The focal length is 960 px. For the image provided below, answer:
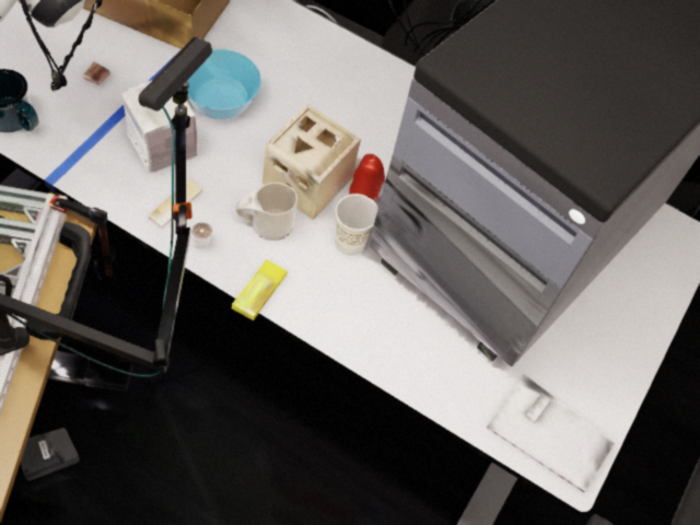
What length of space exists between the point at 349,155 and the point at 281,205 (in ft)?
0.580

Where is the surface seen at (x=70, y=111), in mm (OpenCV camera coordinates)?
(-612, -331, 2099)

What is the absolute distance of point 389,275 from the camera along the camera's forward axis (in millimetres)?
1984

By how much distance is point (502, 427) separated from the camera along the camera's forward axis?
1.831m

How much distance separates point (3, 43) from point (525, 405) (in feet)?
4.595

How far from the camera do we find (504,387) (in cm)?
188.4

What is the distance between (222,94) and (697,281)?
1125 millimetres

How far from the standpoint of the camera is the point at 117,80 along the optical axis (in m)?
2.158

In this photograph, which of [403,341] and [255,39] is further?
[255,39]

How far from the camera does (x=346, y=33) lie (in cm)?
231.6

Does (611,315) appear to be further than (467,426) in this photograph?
Yes

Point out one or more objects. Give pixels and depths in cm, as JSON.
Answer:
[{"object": "mug", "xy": [271, 218], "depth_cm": 191.3}, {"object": "power brick", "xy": [36, 453], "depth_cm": 243.1}, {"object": "wooden shape sorter box", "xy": [305, 185], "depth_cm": 206.7}, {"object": "paper cup", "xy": [359, 210], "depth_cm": 196.6}]

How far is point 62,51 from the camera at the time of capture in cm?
218.1

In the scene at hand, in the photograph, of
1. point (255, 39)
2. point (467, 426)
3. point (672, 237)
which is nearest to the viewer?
point (467, 426)

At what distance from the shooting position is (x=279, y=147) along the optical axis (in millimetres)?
1947

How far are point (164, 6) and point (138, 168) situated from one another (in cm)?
38.1

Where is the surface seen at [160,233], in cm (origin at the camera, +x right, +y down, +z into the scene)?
(-38.9, -5.9, 196.8)

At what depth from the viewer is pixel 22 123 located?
2.034 m
